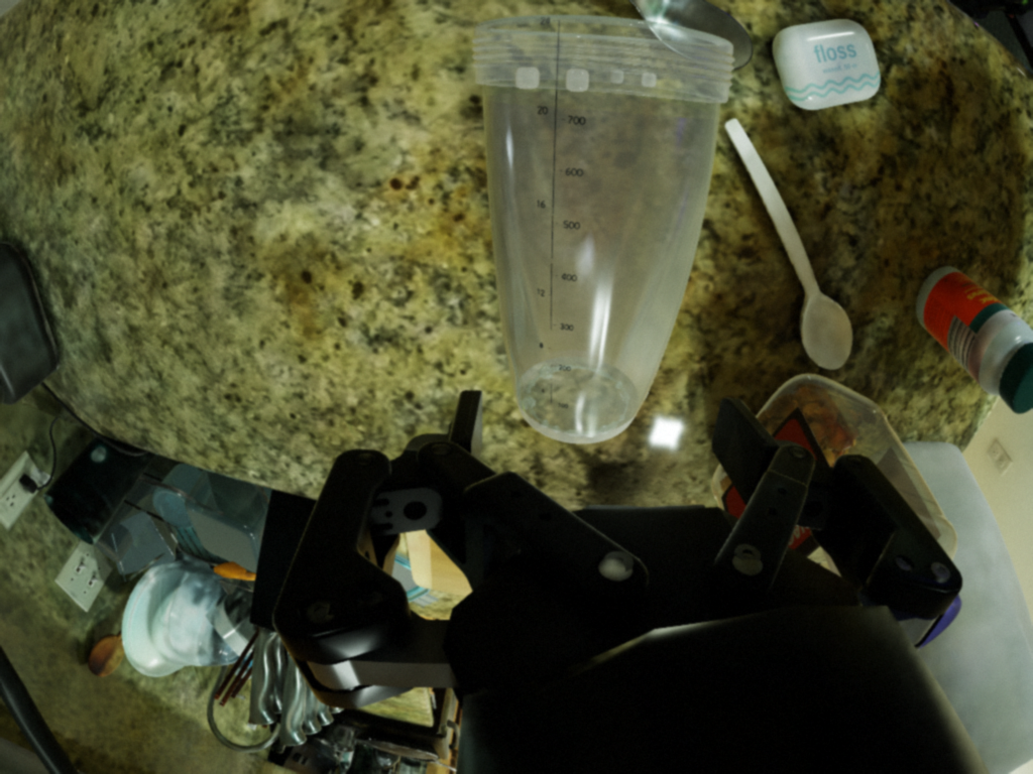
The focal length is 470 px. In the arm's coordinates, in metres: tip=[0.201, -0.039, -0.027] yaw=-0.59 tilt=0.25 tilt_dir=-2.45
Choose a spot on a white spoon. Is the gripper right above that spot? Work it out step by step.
White spoon: pixel (827, 341)
Spot straight below the gripper: (596, 368)
Offset right in the image ≈ 0.161 m
Offset up in the image ≈ -0.016 m, after correcting for the viewing angle (in raw pixels, the point is above the landing spot)
Image right, in the arm's axes = (cos(yaw), sin(yaw)) = (cos(-0.59), sin(-0.59)) = (0.831, -0.556)
Image up, in the arm's axes = (-sin(yaw), cos(yaw)) = (0.556, 0.831)
Move = offset right · image right + offset up · image up = 0.161 · (0.831, -0.556) + (-0.016) · (0.556, 0.831) = (0.125, -0.103) m
Target = tip + move = (0.201, -0.039) + (0.125, -0.103) = (0.326, -0.142) m
Distance to move = √(0.125² + (-0.103)²) = 0.162 m
Lined up (within 0.02 m)? 0.162 ≥ 0.02, so no
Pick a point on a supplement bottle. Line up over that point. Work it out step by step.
Supplement bottle: pixel (979, 335)
Spot straight below the gripper: (596, 368)
Offset right in the image ≈ 0.229 m
Offset up in the image ≈ 0.033 m
Image right, in the arm's axes = (cos(yaw), sin(yaw)) = (cos(-0.59), sin(-0.59)) = (0.831, -0.556)
Image up, in the arm's axes = (-sin(yaw), cos(yaw)) = (0.556, 0.831)
Move = offset right · image right + offset up · image up = 0.229 · (0.831, -0.556) + 0.033 · (0.556, 0.831) = (0.209, -0.100) m
Target = tip + move = (0.201, -0.039) + (0.209, -0.100) = (0.410, -0.139) m
Distance to move = √(0.209² + (-0.100)²) = 0.232 m
Lined up before the move (within 0.02 m)? 0.232 ≥ 0.02, so no
